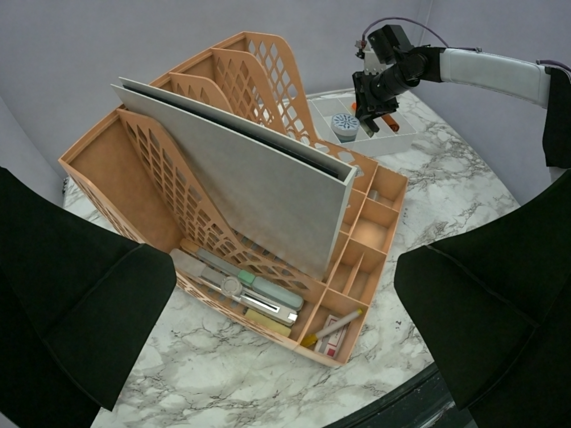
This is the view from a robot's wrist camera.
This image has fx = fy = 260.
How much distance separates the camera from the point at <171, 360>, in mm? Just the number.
327
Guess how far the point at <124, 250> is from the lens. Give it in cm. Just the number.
7
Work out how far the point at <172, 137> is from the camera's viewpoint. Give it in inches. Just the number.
8
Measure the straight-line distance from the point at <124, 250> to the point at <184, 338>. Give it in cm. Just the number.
35
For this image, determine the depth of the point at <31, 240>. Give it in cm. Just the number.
3
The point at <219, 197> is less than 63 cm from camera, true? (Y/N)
Y
